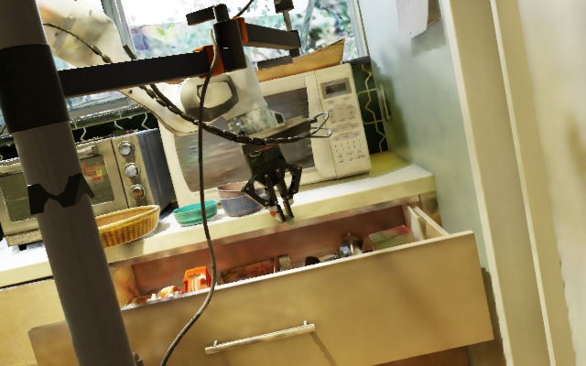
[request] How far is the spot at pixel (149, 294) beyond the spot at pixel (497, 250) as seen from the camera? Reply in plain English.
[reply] The depth gap between the spot at pixel (497, 250) and the farther spot at pixel (149, 294) is 55 cm.
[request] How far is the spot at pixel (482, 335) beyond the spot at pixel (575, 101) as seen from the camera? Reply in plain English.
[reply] The depth gap between the spot at pixel (575, 101) and the farther spot at pixel (482, 335) is 27 cm.
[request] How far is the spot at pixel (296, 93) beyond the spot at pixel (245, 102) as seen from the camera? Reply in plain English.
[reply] The depth gap between the spot at pixel (245, 102) and the farther spot at pixel (296, 93) is 37 cm.
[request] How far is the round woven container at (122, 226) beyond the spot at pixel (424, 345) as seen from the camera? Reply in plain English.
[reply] The depth gap between the spot at pixel (424, 345) and the farther round woven container at (122, 226) is 31 cm.
